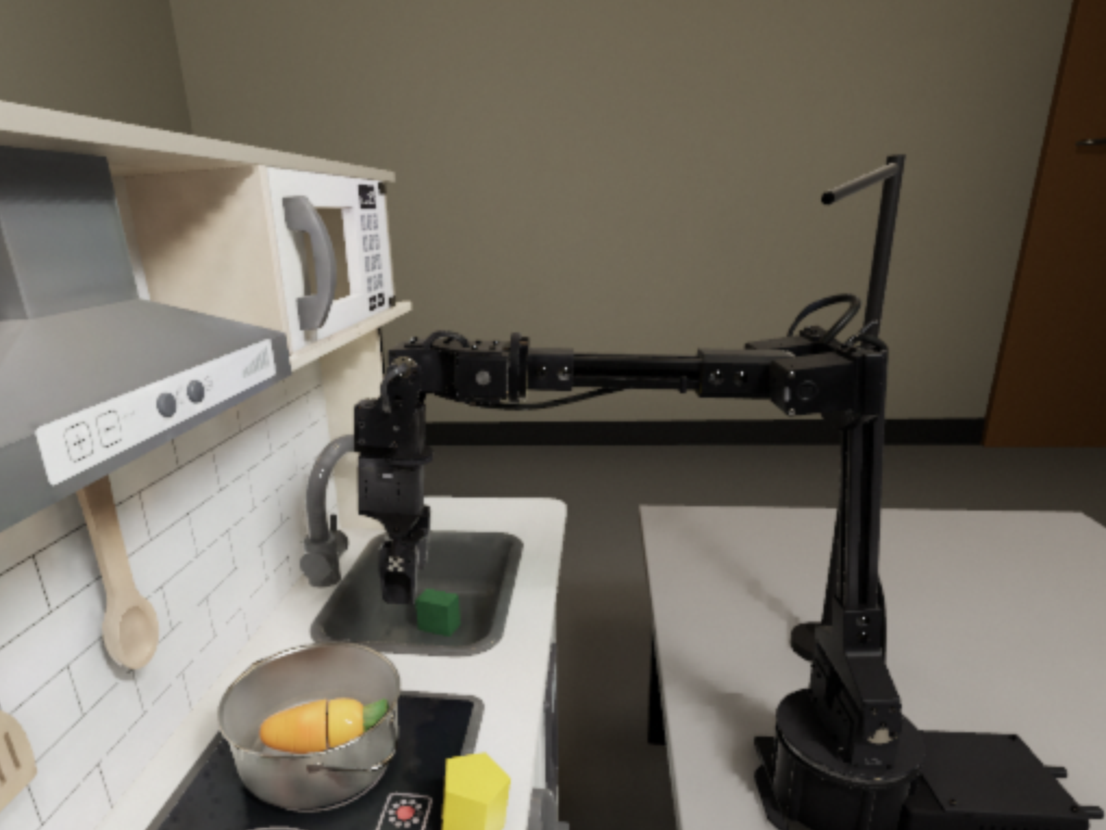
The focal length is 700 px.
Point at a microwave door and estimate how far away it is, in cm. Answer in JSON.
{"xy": [353, 229], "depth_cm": 63.3}
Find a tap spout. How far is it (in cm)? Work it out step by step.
Position in the image: (318, 483)
Edge pixels: (310, 538), (338, 436)
Apparent size = √((338 − 310)² + (538 − 436)²) = 106 px
Actual size ≈ 10.8 cm
Distance = focal length × actual size / apparent size = 700 × 10.8 / 106 = 71.3 cm
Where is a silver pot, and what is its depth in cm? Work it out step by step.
Position in the image: (311, 770)
Edge pixels: (232, 752), (399, 696)
Apparent size = √((399 − 232)² + (752 − 696)²) = 176 px
Actual size ≈ 10.8 cm
Distance = focal length × actual size / apparent size = 700 × 10.8 / 176 = 43.0 cm
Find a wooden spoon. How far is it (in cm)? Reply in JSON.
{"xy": [129, 635], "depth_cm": 44.9}
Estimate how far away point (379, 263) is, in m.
0.701
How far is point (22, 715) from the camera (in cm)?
38.9
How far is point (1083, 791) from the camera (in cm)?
56.5
